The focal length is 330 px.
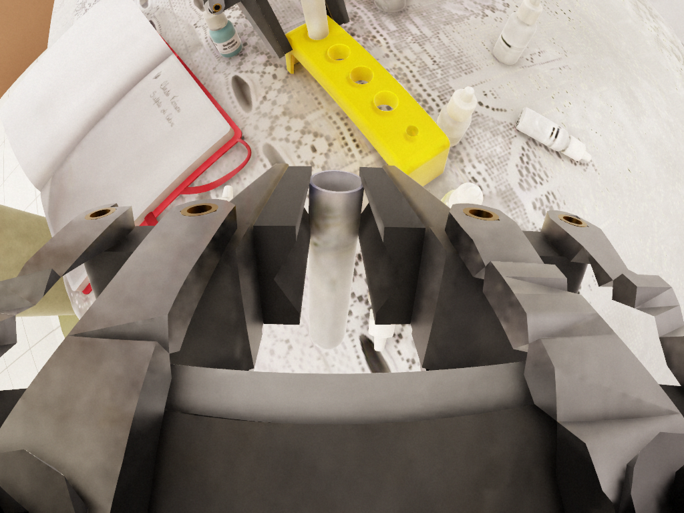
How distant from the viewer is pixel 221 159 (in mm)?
257

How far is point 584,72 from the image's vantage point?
250 millimetres

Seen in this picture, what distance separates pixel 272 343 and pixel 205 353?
194 mm

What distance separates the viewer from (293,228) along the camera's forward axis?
5.7 centimetres

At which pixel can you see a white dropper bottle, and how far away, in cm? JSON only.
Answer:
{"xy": [537, 127], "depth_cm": 22.6}

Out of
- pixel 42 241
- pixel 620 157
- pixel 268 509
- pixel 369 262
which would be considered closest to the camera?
pixel 268 509

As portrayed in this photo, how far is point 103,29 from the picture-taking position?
231 millimetres

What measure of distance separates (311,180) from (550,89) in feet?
0.965

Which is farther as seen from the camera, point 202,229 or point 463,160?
point 463,160

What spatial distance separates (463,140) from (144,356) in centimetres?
27.4

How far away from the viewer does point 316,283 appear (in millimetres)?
115

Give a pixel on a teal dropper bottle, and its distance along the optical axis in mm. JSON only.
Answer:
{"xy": [226, 37], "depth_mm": 240}

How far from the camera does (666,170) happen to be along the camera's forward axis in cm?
23.4

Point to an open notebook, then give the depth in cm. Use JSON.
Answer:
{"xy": [115, 107], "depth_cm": 25.9}

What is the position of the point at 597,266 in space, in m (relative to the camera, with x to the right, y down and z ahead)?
(0.036, 0.001, 0.037)

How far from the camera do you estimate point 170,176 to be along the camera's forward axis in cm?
24.3

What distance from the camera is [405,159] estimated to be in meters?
0.196

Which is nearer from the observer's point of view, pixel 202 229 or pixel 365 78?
pixel 202 229

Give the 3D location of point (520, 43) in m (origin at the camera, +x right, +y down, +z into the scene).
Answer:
(0.155, -0.185, 0.219)

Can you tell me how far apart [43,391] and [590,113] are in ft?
1.260

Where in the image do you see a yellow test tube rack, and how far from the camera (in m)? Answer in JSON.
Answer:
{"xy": [401, 132], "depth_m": 0.198}
